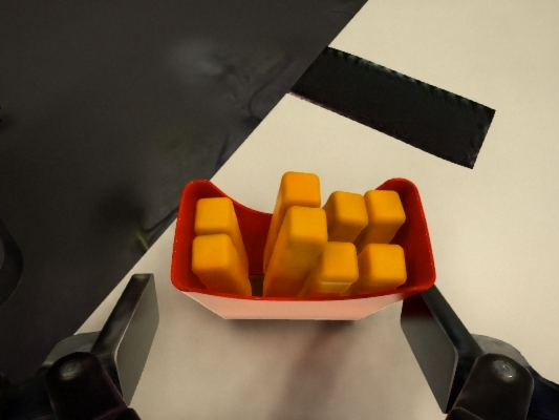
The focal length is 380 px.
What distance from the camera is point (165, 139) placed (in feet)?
3.894

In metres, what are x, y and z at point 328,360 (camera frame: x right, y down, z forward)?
(0.021, 0.064, 0.164)

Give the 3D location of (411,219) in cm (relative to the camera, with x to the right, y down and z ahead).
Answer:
(4.2, 0.3, 12.4)

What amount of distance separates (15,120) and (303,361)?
140.3cm

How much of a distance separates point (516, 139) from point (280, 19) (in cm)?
143.4

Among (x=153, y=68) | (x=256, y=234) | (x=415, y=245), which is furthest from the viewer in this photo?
(x=153, y=68)

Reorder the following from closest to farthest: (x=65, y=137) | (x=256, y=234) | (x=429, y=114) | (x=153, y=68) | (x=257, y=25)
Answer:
(x=256, y=234) < (x=429, y=114) < (x=65, y=137) < (x=153, y=68) < (x=257, y=25)

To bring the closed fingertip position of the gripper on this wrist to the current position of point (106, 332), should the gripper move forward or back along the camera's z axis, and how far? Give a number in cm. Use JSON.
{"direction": "back", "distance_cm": 4.6}

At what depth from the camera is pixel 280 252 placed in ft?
0.384

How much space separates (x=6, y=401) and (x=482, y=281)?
185mm

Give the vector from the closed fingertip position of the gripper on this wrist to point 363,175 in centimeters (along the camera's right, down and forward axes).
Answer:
(4.6, -4.3, 6.3)

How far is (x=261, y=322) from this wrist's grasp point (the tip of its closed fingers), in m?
0.036

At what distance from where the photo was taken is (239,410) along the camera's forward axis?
153 mm

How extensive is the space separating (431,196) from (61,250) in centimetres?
104.6

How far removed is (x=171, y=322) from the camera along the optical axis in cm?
16.8

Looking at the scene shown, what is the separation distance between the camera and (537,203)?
0.668 feet

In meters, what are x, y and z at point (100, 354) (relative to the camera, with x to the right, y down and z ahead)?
(-0.045, 0.036, 0.094)

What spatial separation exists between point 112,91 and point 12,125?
0.333 metres

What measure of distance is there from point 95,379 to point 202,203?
5.8 cm

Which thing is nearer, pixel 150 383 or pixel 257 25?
pixel 150 383

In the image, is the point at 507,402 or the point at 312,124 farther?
the point at 312,124

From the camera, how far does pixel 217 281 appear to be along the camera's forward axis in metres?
0.121

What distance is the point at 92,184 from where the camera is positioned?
110.1cm

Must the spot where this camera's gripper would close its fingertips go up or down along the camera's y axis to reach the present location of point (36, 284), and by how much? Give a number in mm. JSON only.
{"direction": "down", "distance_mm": 166}

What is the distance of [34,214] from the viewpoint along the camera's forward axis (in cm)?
104.7

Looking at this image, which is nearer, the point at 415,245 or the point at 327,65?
the point at 415,245

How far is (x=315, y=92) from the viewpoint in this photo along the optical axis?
0.774 ft
